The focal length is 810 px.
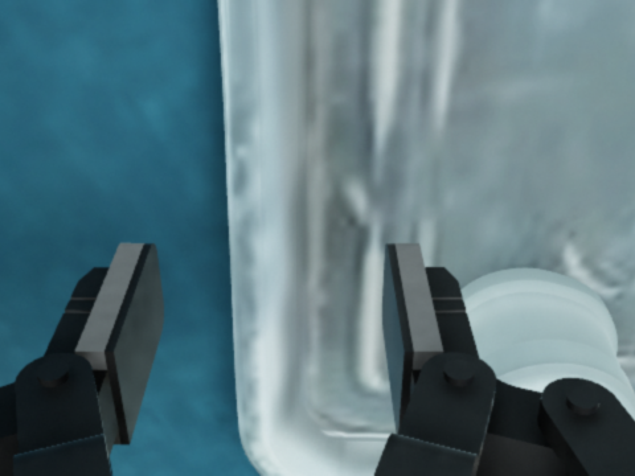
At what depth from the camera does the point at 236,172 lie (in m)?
0.213

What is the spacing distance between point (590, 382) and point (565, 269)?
121 mm

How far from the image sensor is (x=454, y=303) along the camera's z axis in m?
0.155

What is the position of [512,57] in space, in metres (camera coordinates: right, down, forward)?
(0.051, -0.047, 0.212)

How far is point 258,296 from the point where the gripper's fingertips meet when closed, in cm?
6.3

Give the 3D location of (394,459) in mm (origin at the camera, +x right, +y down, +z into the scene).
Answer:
(10, 30, 109)

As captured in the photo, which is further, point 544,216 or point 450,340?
point 544,216

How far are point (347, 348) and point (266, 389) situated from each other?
3.0cm

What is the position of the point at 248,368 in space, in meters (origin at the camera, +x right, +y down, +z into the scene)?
(-0.021, 0.040, 0.247)

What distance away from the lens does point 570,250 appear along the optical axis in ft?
0.794

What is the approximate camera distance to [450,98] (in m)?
0.218

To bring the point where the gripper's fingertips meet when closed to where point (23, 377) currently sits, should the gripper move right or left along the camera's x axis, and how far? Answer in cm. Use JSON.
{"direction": "left", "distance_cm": 3.7}

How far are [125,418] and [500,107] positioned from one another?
0.130 m

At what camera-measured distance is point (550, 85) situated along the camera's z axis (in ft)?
0.707

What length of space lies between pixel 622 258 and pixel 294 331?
0.102 metres

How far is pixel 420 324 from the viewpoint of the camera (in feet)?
0.470

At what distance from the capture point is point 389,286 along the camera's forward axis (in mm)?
161

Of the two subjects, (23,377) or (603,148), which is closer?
(23,377)

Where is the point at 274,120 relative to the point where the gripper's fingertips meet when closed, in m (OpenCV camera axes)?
(-0.001, -0.041, 0.039)

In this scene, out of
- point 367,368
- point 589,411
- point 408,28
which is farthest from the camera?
point 367,368

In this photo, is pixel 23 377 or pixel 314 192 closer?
pixel 23 377

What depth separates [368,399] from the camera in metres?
0.275

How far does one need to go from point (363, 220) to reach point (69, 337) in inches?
4.37

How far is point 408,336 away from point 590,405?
0.106 feet

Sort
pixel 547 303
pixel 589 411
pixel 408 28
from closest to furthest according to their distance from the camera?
pixel 589 411 → pixel 408 28 → pixel 547 303

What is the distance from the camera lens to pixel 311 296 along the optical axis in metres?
0.253

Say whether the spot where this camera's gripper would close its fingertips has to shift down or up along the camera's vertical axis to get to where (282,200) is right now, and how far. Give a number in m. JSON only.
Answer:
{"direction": "up", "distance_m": 0.021}
